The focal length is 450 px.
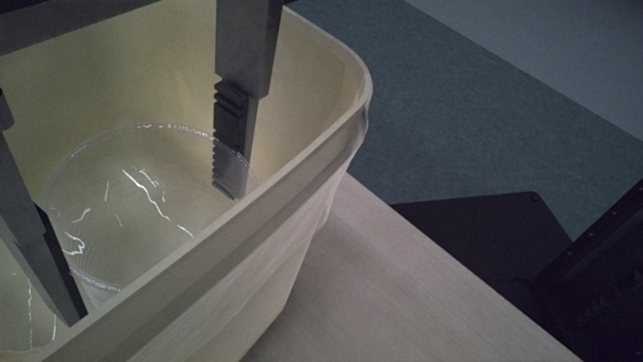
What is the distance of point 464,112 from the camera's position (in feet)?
4.89

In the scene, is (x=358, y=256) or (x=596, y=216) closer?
(x=358, y=256)

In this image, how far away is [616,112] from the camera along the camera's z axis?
1.70 metres

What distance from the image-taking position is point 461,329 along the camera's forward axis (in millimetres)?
260

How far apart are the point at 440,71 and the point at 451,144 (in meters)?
0.39

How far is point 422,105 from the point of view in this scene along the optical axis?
1.47 metres

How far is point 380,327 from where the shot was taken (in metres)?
0.25

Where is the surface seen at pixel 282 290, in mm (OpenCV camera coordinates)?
(-18, 50, 208)

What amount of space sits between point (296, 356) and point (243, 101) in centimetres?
14.2

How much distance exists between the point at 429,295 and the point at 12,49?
9.81 inches

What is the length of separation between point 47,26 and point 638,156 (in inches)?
72.15

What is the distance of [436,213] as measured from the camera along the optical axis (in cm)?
71.7

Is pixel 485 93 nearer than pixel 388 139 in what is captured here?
No

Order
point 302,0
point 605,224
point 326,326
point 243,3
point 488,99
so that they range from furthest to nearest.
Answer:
point 302,0, point 488,99, point 605,224, point 326,326, point 243,3

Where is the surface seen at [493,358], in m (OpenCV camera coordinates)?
(0.095, 0.098, 0.252)

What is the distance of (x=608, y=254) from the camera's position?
531 mm

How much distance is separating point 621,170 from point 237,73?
5.365 feet

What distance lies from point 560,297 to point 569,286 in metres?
0.02

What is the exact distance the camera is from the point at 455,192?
1.23m

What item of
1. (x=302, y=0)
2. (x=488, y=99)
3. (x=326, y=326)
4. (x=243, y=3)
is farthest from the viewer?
(x=302, y=0)

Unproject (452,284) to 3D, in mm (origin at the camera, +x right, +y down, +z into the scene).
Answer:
(81, 64, 280)

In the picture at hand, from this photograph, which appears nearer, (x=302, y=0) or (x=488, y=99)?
(x=488, y=99)

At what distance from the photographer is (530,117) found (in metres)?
1.55
